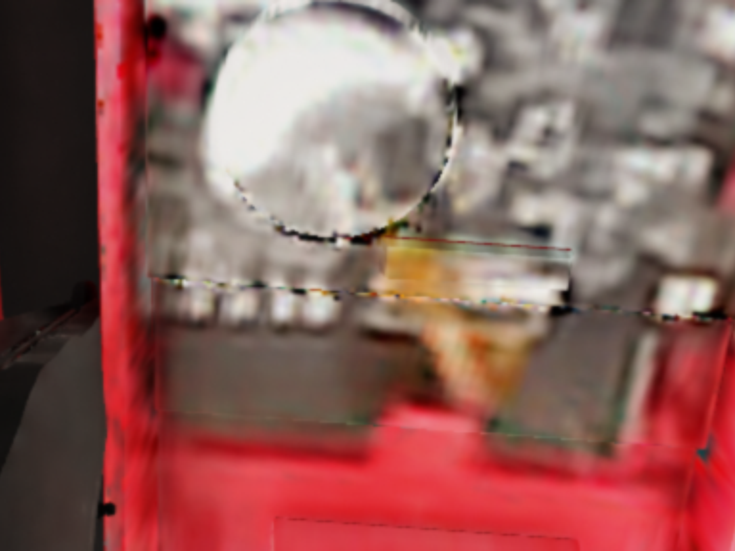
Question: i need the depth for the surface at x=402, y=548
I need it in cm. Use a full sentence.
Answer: The image puts the surface at x=402, y=548 at a depth of 11.5 cm.

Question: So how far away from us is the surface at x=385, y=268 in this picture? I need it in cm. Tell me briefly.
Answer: The scene depth at the surface at x=385, y=268 is 10.0 cm.

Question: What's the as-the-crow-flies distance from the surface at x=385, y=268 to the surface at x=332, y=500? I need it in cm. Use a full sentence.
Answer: A string stretched from the surface at x=385, y=268 to the surface at x=332, y=500 would measure 3.1 cm.

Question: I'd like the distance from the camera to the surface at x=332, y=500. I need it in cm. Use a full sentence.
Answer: From the lens, the surface at x=332, y=500 is about 11.7 cm away.

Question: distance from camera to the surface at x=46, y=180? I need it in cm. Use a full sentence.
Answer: The surface at x=46, y=180 has a depth from the camera of 11.5 cm.

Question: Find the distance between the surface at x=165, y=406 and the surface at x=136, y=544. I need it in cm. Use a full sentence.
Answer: The actual distance between the surface at x=165, y=406 and the surface at x=136, y=544 is close to 1.5 cm.

